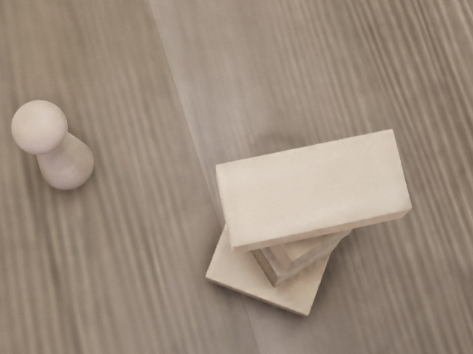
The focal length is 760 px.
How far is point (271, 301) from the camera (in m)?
0.31
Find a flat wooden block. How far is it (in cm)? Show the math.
Pixel: (372, 173)
Endpoints: (223, 209), (402, 171)
Size in pixels = √((402 - 223)² + (209 - 171)²) = 183 px
Physical size ≈ 6.2 cm
Distance from the camera = focal length × physical size / size in pixels = 760 × 6.2 / 183 = 25.7 cm
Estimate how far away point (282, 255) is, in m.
0.27
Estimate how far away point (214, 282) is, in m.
0.32
